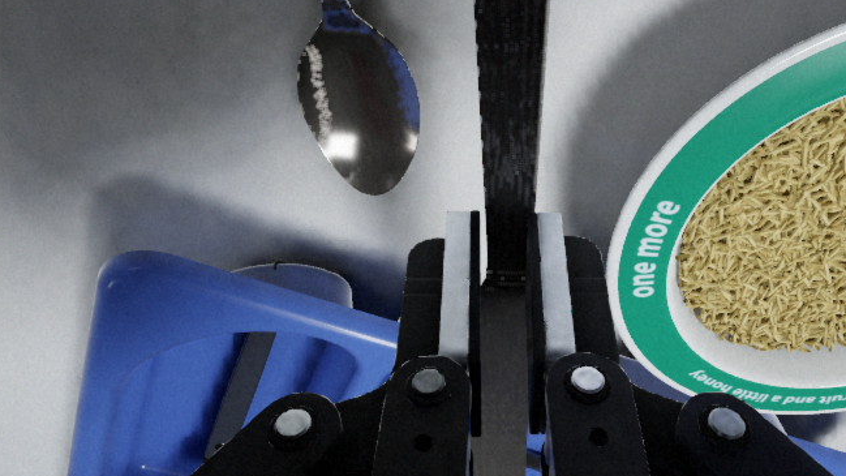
gripper has to go right for the ribbed spoon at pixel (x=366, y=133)?
no

5cm forward along the gripper axis — would that still leave it short of the ribbed spoon?
yes

